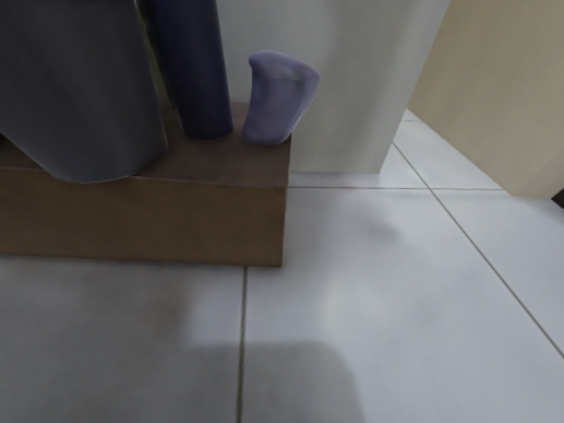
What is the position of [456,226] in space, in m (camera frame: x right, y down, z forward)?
(0.425, 0.034, 0.438)

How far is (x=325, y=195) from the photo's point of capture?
507 millimetres

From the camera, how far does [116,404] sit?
27.1 cm

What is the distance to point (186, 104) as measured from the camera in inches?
10.33

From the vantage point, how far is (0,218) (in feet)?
1.052

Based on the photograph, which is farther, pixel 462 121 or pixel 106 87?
pixel 462 121

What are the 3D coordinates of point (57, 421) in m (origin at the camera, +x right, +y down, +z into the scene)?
(-0.228, 0.217, 0.266)

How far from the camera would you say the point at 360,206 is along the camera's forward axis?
0.482 metres

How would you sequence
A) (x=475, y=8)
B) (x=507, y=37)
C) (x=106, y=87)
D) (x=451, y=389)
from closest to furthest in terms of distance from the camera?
(x=106, y=87)
(x=451, y=389)
(x=507, y=37)
(x=475, y=8)

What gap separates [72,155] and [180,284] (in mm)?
230

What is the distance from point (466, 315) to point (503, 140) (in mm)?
582

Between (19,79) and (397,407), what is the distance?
1.538ft

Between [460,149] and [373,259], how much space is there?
0.669 m

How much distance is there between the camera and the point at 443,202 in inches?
19.38

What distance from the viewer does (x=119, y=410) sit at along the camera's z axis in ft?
0.879

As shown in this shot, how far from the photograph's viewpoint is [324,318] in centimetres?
31.9

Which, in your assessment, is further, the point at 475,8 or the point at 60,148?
the point at 475,8
